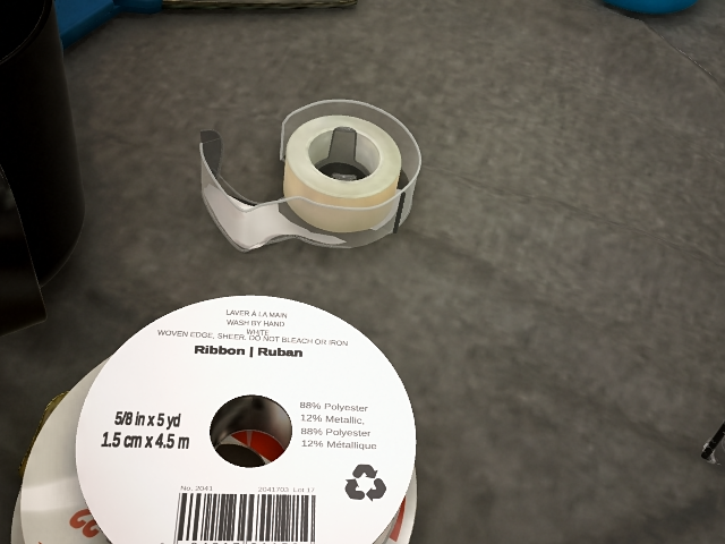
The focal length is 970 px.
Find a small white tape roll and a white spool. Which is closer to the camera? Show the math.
Small white tape roll: pixel (313, 212), depth ≈ 34.9 cm
White spool: pixel (173, 367), depth ≈ 24.6 cm
Comparison: 24.6 < 34.9
Closer to the camera: white spool
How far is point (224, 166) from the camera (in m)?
0.381
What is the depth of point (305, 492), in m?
0.231
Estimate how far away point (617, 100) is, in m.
0.446
